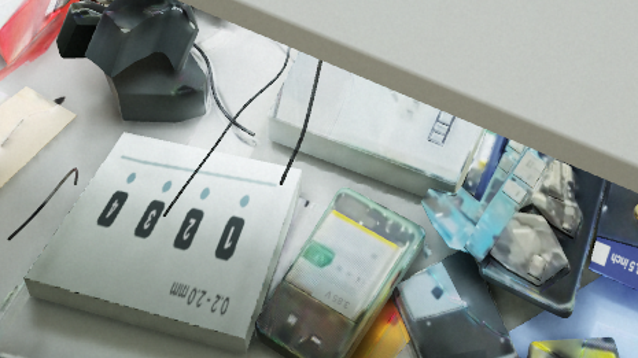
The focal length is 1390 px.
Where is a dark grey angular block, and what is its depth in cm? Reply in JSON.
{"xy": [152, 82], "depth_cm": 120.8}
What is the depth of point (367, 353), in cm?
111.4
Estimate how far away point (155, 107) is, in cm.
121.2
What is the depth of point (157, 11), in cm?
116.5
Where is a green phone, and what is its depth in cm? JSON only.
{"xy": [346, 350], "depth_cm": 109.8}
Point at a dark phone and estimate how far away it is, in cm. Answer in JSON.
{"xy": [465, 338], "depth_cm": 111.8}
